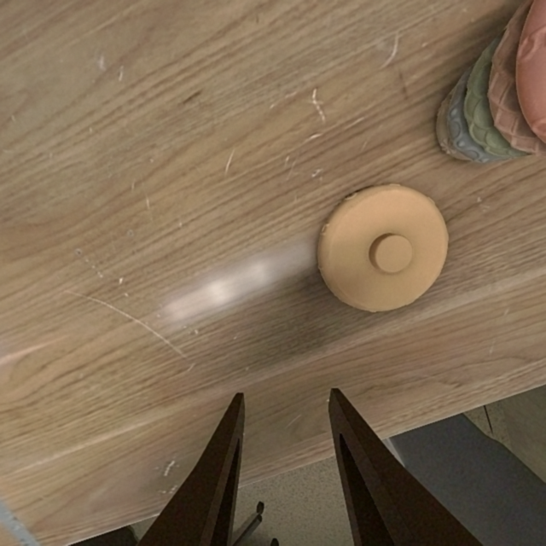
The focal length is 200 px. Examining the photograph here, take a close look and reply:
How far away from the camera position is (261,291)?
0.544 ft

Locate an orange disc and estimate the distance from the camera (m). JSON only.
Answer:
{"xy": [374, 274], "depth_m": 0.145}

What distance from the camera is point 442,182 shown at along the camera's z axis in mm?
150

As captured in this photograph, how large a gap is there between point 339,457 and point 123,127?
0.741ft

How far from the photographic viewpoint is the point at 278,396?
0.186 meters

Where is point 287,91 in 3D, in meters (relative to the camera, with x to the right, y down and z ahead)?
(0.010, -0.124, 0.137)

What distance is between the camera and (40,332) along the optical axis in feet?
0.565

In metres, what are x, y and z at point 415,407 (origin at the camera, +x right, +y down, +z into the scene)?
(0.134, 0.127, 0.189)

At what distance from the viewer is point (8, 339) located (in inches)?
6.83

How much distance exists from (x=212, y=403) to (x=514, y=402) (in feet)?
5.891

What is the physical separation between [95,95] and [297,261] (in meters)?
0.182

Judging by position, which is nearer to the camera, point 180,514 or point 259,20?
point 180,514

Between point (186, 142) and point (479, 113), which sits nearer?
point (479, 113)

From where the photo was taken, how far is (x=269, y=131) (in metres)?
0.142

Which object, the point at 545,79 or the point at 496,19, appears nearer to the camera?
the point at 545,79

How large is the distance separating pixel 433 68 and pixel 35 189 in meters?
0.296

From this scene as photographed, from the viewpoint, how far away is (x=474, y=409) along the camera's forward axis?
122.6 cm

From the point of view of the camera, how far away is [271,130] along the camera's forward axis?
0.467ft
